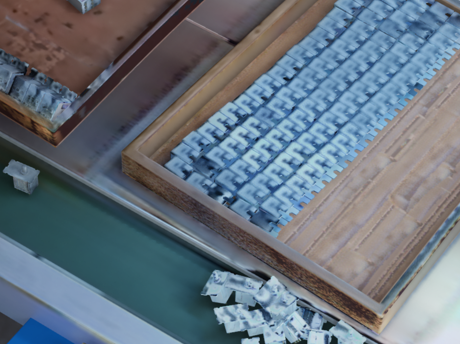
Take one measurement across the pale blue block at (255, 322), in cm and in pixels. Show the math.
True span ≈ 4.2 cm
Opposite edges: (239, 326), (272, 318)
Span in the image = √((272 − 239)² + (326 − 318)²) = 34 px
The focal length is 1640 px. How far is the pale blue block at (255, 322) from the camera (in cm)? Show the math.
Depth = focal length × true span ÷ span in the image = 1640 × 4.2 ÷ 34 = 202.6 cm
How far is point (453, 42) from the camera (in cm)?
223.5
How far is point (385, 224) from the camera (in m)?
2.084
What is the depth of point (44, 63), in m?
2.099
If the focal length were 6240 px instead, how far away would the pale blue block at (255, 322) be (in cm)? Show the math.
Depth = focal length × true span ÷ span in the image = 6240 × 4.2 ÷ 34 = 770.8 cm
